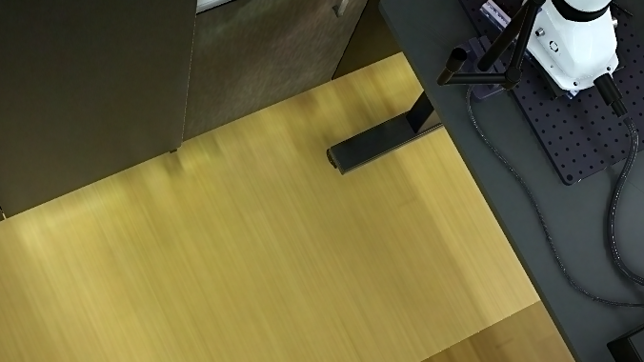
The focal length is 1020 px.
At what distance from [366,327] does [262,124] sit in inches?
24.17

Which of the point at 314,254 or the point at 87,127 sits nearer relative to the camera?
the point at 87,127

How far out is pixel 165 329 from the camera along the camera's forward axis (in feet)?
8.463

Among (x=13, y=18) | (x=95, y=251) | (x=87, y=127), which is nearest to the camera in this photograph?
(x=13, y=18)

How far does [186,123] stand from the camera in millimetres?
2502

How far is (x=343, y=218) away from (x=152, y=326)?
575 mm

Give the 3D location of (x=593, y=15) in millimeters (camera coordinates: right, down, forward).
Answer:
(496, -302, 1870)

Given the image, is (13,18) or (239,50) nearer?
(13,18)

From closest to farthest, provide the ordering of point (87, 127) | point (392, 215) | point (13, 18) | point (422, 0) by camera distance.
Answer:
point (13, 18) < point (422, 0) < point (87, 127) < point (392, 215)

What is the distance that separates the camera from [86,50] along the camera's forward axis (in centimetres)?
182.9

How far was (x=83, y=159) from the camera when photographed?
92.85 inches

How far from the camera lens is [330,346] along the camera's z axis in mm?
2638

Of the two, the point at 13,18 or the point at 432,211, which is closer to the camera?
the point at 13,18

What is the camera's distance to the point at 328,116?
2827 mm

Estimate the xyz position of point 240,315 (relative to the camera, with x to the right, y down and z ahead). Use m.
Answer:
(-0.208, 0.345, 2.622)

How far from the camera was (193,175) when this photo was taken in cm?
271.1

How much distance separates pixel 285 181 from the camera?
9.022 feet

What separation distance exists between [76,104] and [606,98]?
1028 millimetres

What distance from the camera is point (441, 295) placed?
8.957 ft

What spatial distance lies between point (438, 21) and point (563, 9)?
0.835 ft

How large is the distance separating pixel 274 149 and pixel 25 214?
26.35 inches

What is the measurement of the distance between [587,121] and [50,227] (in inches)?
54.16

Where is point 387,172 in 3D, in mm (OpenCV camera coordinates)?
(179, -22, 2808)
